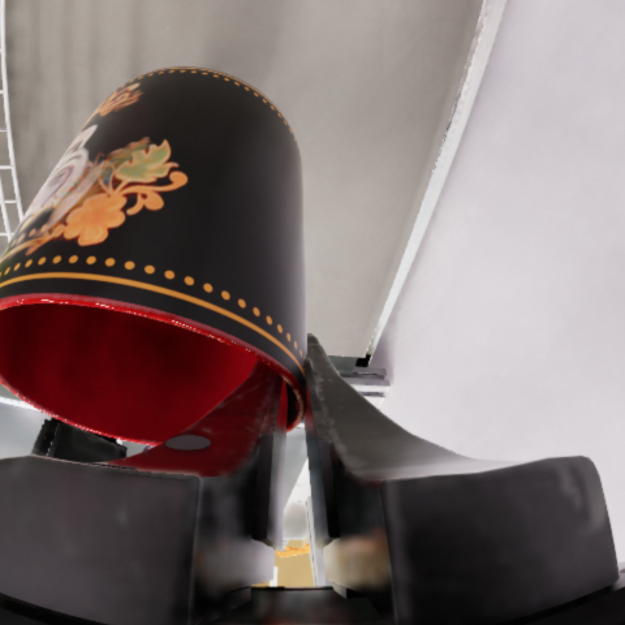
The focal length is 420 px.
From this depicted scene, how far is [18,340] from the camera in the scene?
0.397 ft

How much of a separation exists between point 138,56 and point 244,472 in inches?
11.32

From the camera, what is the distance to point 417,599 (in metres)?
0.03

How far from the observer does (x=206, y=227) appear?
0.308 ft

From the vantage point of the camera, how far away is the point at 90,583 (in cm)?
2.3

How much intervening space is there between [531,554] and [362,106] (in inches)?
11.80

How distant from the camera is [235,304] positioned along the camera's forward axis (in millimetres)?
90

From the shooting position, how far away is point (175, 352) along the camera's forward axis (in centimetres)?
17.9

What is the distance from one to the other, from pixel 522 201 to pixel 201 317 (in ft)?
0.89

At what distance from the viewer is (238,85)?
0.14m

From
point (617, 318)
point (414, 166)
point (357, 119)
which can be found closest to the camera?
point (617, 318)

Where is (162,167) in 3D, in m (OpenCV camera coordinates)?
(-0.039, -0.037, 0.098)

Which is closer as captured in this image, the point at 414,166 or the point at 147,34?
the point at 147,34

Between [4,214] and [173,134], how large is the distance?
226 mm

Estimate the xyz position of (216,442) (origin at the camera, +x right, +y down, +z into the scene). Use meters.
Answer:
(-0.016, 0.022, 0.068)

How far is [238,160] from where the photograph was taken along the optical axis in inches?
4.50

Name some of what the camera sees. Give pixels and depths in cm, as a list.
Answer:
- black mug (132, 283): 7.8 cm

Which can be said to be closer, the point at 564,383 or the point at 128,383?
the point at 128,383
